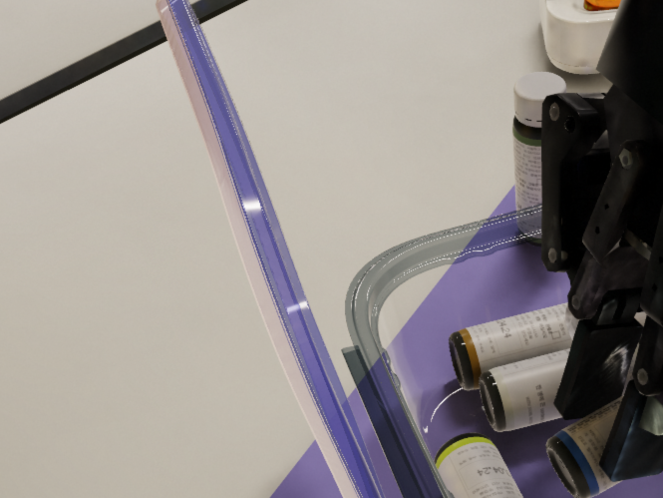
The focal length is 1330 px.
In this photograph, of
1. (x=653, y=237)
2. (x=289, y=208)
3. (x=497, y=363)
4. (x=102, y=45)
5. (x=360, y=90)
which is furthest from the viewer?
(x=102, y=45)

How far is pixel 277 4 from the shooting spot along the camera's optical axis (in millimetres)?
774

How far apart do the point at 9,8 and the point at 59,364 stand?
320mm

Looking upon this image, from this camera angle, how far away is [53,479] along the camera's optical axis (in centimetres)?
52.0

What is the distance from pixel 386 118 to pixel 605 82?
0.11 metres

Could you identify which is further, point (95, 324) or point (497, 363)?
point (95, 324)

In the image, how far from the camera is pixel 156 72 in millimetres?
735

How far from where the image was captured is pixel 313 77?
2.332 ft

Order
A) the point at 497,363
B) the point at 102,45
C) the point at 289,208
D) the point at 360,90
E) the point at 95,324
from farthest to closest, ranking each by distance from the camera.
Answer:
the point at 102,45, the point at 360,90, the point at 289,208, the point at 95,324, the point at 497,363

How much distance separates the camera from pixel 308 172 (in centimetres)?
64.8

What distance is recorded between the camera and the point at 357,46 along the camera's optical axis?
0.73 m

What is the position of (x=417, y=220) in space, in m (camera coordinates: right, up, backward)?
(0.039, 0.013, -0.610)

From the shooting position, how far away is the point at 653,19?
0.35 meters

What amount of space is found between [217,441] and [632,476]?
17.1 centimetres

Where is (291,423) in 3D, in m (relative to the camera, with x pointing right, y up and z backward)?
(-0.016, -0.069, -0.526)

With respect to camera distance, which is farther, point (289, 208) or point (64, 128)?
point (64, 128)

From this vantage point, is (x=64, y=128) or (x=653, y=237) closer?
(x=653, y=237)

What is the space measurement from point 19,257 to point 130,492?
0.16 metres

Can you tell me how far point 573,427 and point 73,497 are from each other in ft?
0.65

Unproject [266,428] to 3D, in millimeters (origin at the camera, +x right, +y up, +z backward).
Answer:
(-26, -71, -525)

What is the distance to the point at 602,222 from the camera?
0.41 meters

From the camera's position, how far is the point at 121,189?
65.7 centimetres

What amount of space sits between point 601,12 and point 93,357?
0.30 metres
